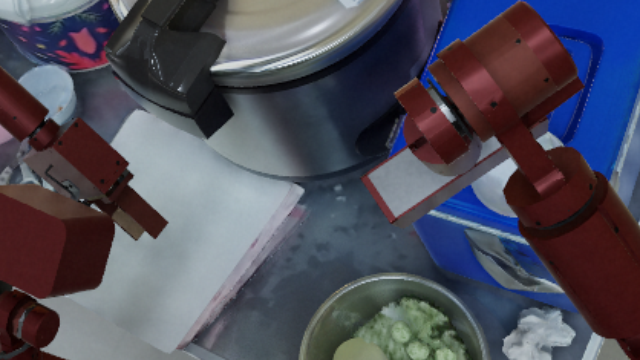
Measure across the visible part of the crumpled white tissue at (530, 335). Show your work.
Real size ≈ 5.5 cm
Edge pixels: (517, 321), (551, 356)
Apparent size = √((551 - 517)² + (356 - 321)²) = 49 px
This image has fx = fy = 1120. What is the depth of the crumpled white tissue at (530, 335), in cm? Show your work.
Depth = focal length · real size / apparent size = 1120 · 5.5 / 49 = 125.7 cm
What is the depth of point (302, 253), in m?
1.448
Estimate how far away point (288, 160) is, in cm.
141.2
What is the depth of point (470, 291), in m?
1.376
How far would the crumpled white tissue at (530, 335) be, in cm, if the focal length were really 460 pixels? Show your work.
Depth = focal length · real size / apparent size = 460 · 5.5 / 49 = 51.6 cm
